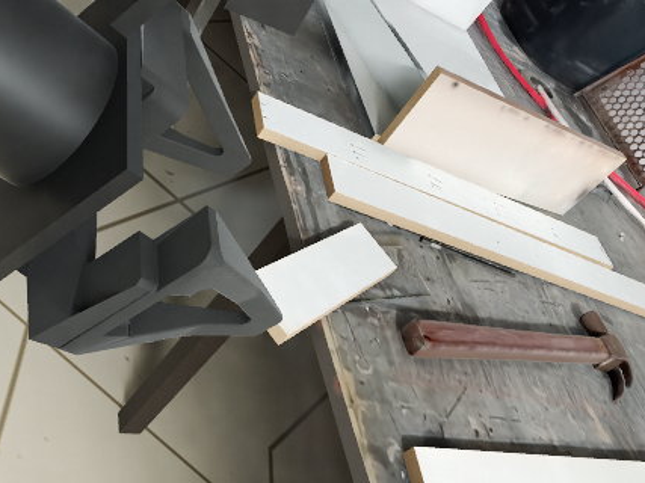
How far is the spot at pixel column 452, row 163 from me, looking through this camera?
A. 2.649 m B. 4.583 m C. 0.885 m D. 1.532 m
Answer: C
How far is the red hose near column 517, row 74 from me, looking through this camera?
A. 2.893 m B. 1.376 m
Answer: B
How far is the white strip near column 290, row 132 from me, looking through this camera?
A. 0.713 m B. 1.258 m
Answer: A
